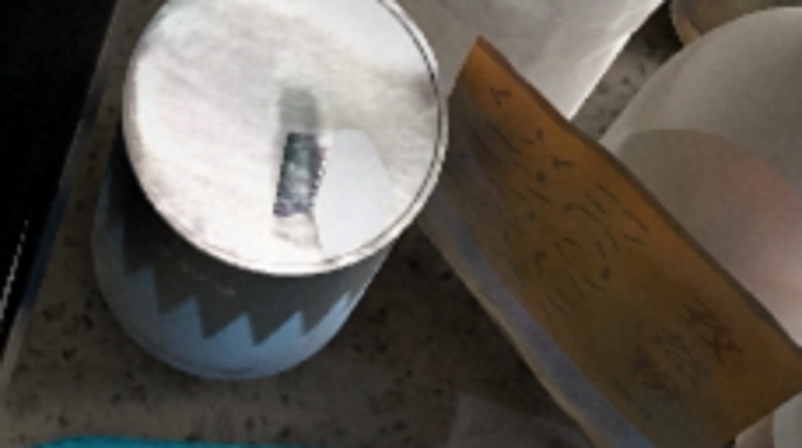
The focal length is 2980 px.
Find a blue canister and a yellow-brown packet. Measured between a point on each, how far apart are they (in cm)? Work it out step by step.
Blue canister: pixel (257, 148), depth ≈ 75.2 cm
Yellow-brown packet: pixel (625, 316), depth ≈ 78.3 cm
Offset in the image plane ≈ 10.9 cm
Depth offset = 78.3 - 75.2 = 3.1 cm
Straight-line distance = sqrt(offset in the image plane^2 + depth offset^2) = sqrt(10.9^2 + 3.1^2) = 11.3 cm
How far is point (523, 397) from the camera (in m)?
0.876
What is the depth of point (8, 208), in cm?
83.2
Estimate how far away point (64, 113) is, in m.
0.843
